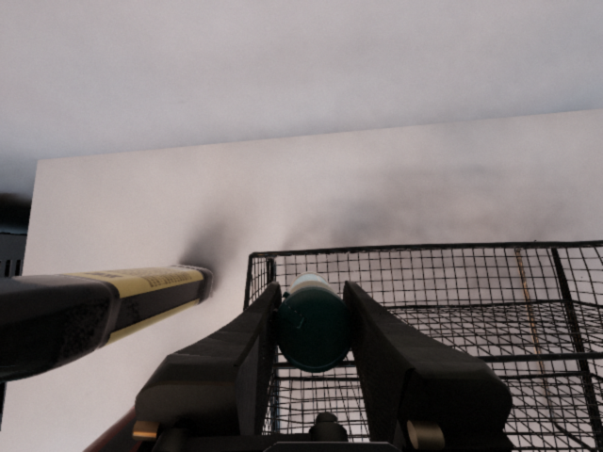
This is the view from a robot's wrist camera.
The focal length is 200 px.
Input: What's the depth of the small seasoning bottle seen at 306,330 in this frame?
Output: I'd estimate 88 mm.
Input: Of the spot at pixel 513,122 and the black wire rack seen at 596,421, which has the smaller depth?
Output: That would be the black wire rack seen at 596,421.
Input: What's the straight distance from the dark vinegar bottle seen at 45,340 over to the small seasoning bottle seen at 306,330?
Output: My estimate is 136 mm.
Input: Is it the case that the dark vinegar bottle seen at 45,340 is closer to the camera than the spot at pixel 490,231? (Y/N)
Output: Y
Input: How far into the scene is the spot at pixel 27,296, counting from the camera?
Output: The spot at pixel 27,296 sits about 102 mm away.
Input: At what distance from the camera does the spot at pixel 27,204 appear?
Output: 502 mm or so.
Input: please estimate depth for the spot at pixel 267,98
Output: That's 236 mm.
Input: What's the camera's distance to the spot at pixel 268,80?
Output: 213 mm from the camera.
